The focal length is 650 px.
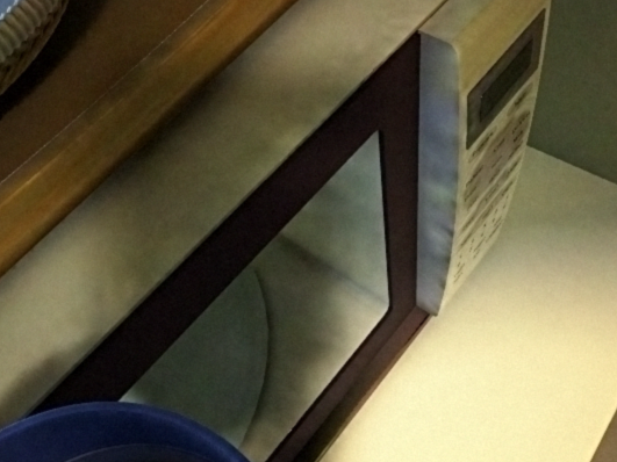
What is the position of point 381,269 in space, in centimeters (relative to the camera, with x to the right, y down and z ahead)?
(5.1, 2.7, 44.7)

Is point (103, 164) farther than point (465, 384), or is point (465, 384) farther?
point (465, 384)

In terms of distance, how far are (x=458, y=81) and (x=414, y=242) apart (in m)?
0.161

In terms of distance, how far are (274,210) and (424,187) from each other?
14.5 cm

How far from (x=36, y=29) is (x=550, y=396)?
1.425ft

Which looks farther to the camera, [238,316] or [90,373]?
[238,316]

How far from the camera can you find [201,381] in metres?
0.474

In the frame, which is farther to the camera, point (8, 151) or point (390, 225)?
point (390, 225)

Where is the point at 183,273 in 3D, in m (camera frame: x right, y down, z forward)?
(-0.047, 0.016, 0.247)

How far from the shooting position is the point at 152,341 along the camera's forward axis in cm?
25.4

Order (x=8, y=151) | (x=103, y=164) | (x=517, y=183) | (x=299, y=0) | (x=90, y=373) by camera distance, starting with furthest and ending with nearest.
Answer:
(x=517, y=183) → (x=299, y=0) → (x=8, y=151) → (x=103, y=164) → (x=90, y=373)

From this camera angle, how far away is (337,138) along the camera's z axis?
287 mm

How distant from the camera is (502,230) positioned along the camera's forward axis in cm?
58.4

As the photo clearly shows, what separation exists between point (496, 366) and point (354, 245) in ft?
0.559

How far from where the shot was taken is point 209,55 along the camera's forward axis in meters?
0.273

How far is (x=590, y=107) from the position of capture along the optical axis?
0.546 meters

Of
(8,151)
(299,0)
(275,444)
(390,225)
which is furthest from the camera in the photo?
(275,444)

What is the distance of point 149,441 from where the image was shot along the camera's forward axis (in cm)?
17.9

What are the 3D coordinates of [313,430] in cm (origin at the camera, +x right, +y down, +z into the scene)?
(0.4, 14.8, 48.1)

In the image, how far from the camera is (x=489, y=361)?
520 mm

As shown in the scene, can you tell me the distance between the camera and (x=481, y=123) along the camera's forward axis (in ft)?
1.142

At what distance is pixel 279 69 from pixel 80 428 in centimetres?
18.3

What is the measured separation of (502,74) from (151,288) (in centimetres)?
21.3
